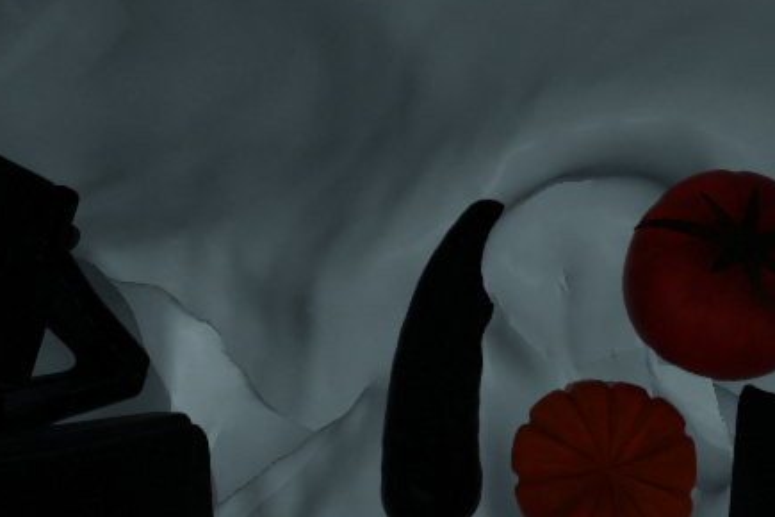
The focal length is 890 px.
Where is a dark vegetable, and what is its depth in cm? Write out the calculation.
Position in the image: (448, 352)
Endpoints: (391, 367), (480, 374)
Size in pixels = √((480 - 391)² + (374 - 367)²) = 89 px
Actual size ≈ 3.4 cm
Distance from the camera = focal length · actual size / size in pixels = 890 · 3.4 / 89 = 34.0 cm
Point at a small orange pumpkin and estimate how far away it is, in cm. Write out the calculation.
Position in the image: (633, 503)
Endpoints: (518, 478), (696, 478)
Size in pixels = 696 - 518 = 178 px
Actual size ≈ 6.1 cm
Distance from the camera = focal length · actual size / size in pixels = 890 · 6.1 / 178 = 30.5 cm
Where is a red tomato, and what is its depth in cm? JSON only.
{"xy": [763, 291], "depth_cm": 30.2}
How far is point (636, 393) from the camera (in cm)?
31.2
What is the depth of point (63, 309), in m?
0.255
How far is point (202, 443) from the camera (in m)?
0.082
